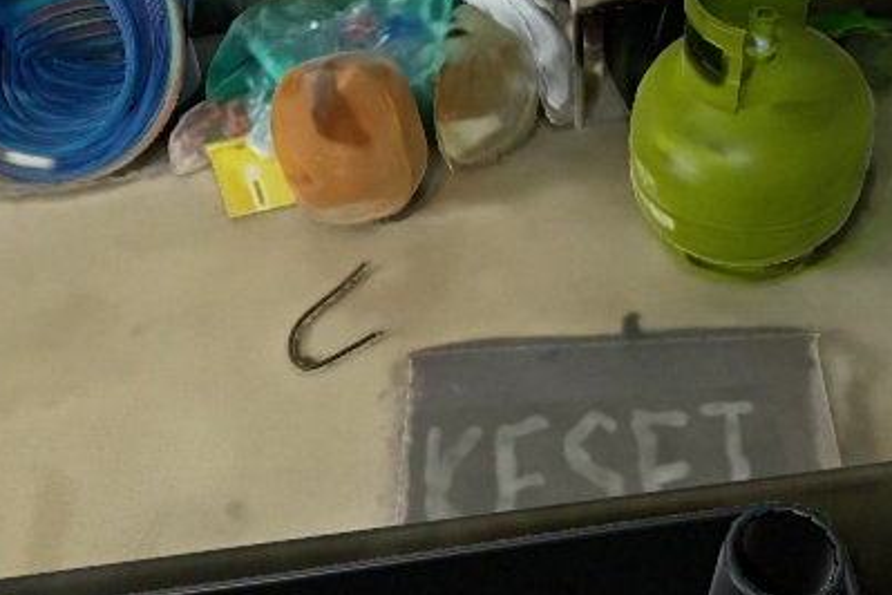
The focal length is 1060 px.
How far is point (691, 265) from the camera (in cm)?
123.1
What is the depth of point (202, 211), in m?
1.327
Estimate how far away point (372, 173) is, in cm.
121.5
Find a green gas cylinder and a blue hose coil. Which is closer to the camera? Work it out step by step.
Green gas cylinder: pixel (720, 101), depth ≈ 105.9 cm
Blue hose coil: pixel (7, 99), depth ≈ 142.7 cm
Depths: 105.9 < 142.7
Closer to the camera: green gas cylinder
